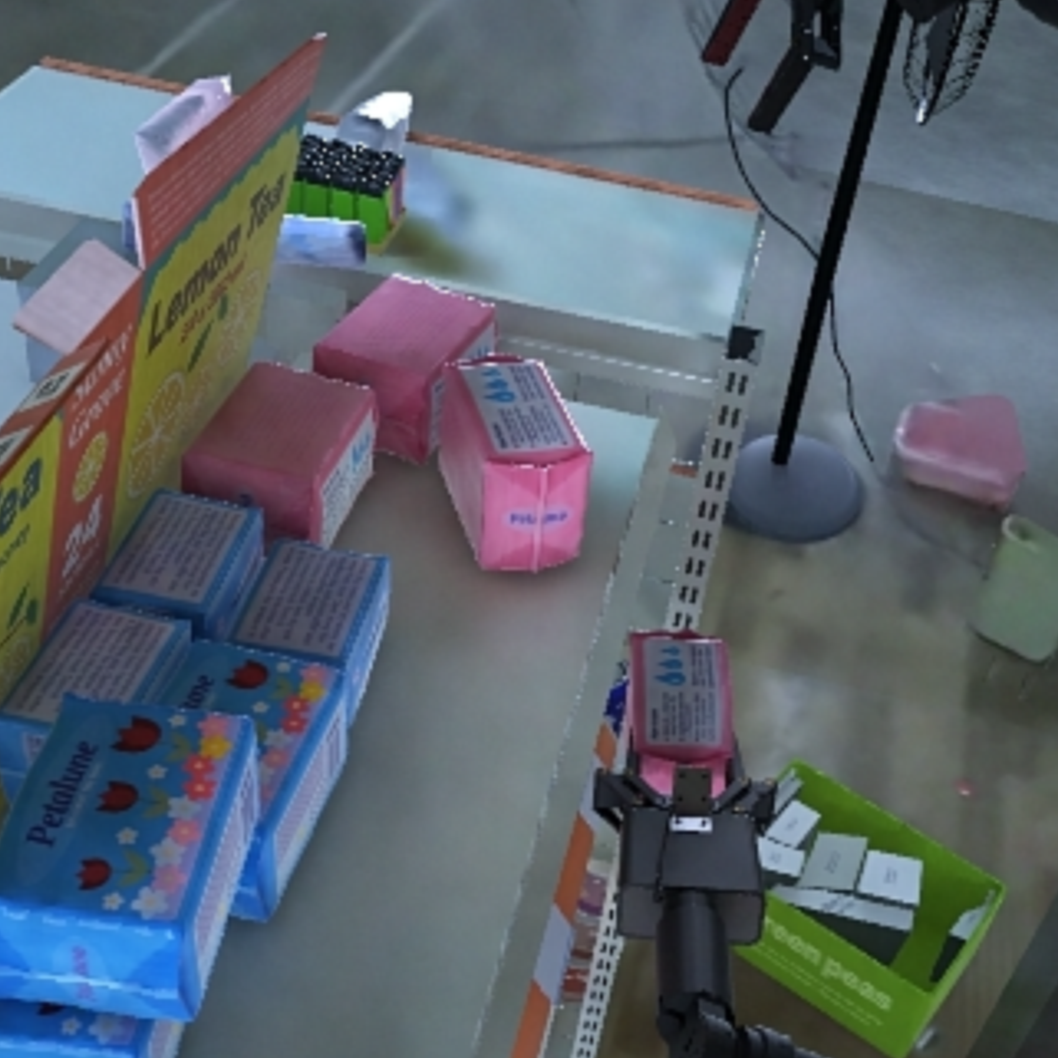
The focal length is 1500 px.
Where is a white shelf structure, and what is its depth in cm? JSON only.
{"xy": [716, 472], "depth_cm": 129.8}
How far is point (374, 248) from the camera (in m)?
1.295
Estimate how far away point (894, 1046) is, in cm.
238.2
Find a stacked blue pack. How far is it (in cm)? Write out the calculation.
Position in the image: (113, 799)
Opposite edges: (92, 1011), (134, 702)
Size in the image = sqrt((134 - 92)**2 + (1011 - 702)**2) = 312 px
True size ~ 15.1 cm
Depth = focal length * true size / size in the image = 1500 * 15.1 / 312 = 72.6 cm
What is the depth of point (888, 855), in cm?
248.3
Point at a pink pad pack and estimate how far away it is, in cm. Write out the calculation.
Position in the image: (522, 449)
Opposite edges: (515, 355), (515, 570)
Size in the image = 570 - 355 = 215 px
True size ~ 16.4 cm
Depth = focal length * true size / size in the image = 1500 * 16.4 / 215 = 114.4 cm
